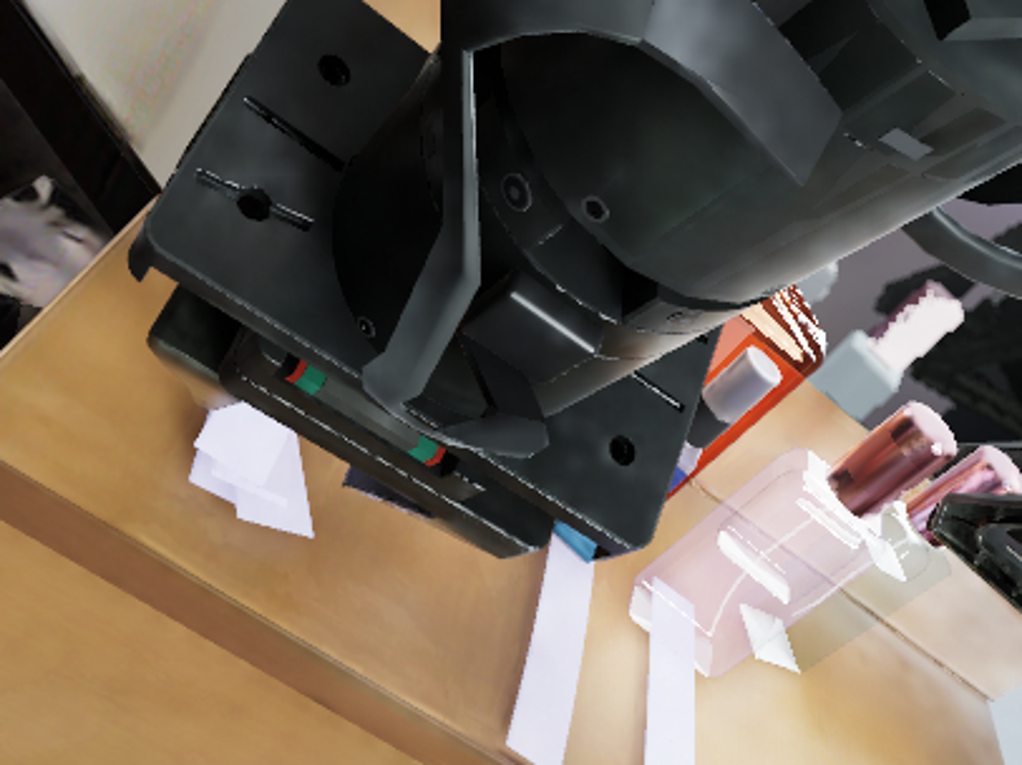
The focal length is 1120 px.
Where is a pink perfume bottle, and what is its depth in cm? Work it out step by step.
Location: (688, 600)
Edge pixels: (712, 512), (801, 618)
Span in the image = sqrt((801 - 712)^2 + (618 - 512)^2) = 138 px
Actual span: about 4.1 cm
Depth = focal length * actual span / span in the image = 1120 * 4.1 / 138 = 33.3 cm
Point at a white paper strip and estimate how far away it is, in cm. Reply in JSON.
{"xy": [552, 635], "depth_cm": 31.3}
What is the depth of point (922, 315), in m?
0.37
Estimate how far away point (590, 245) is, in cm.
15.2
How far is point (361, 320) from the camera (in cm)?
17.9
